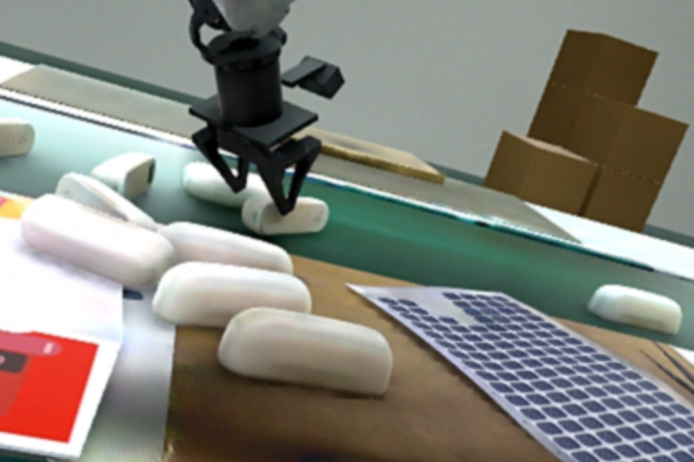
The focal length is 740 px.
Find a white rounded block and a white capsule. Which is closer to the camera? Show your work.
White rounded block: at (116, 237), depth ≈ 49.5 cm
White capsule: at (272, 219), depth ≈ 71.6 cm
Depths: 49.5 < 71.6
Answer: white rounded block
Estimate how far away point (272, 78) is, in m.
0.631
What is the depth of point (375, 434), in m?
0.419
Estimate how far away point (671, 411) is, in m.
0.575
